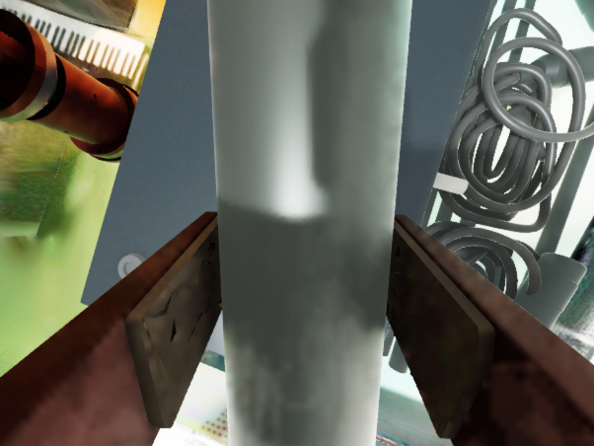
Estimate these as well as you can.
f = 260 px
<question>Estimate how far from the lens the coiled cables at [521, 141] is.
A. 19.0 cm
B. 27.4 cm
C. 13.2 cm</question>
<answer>A</answer>
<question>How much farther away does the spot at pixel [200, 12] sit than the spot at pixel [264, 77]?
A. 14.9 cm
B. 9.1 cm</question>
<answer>A</answer>
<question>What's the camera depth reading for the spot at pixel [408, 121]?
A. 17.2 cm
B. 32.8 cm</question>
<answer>A</answer>
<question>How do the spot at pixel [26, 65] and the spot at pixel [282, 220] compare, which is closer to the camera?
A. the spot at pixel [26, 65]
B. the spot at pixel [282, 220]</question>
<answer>B</answer>
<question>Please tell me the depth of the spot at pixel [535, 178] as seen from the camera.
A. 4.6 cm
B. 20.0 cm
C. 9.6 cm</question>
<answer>B</answer>
